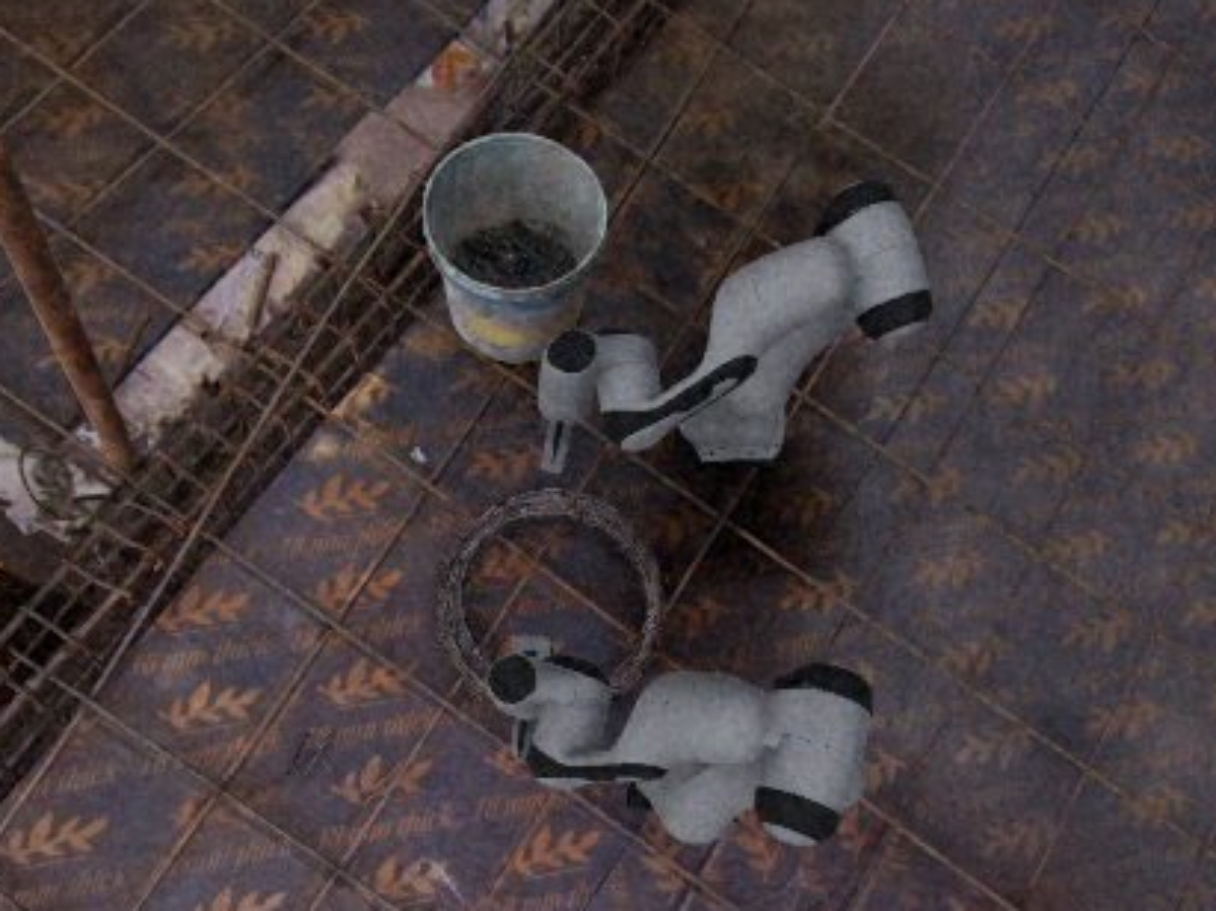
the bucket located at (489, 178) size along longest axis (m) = 0.4
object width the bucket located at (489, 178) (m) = 0.3
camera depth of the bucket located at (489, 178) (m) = 1.8
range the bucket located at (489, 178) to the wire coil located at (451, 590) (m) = 0.8
